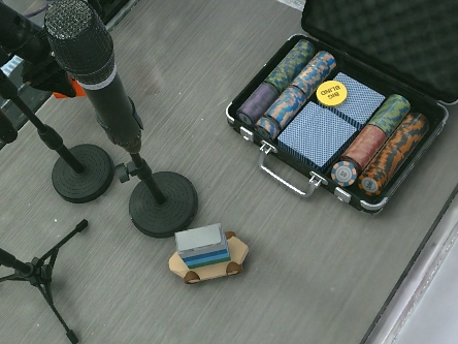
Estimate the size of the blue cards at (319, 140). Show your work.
Physical size ≈ 8.8 cm
Opposite edges: (305, 155), (342, 118)
Size in the image = √((342 - 305)² + (155 - 118)²) = 52 px
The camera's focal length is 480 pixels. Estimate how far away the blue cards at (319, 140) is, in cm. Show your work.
Distance = focal length · physical size / size in the image = 480 · 8.8 / 52 = 81.2 cm
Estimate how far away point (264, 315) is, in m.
0.706
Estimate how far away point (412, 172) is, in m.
0.759
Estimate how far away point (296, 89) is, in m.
0.801
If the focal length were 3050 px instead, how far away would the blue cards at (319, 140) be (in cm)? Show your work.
Distance = focal length · physical size / size in the image = 3050 · 8.8 / 52 = 516.2 cm
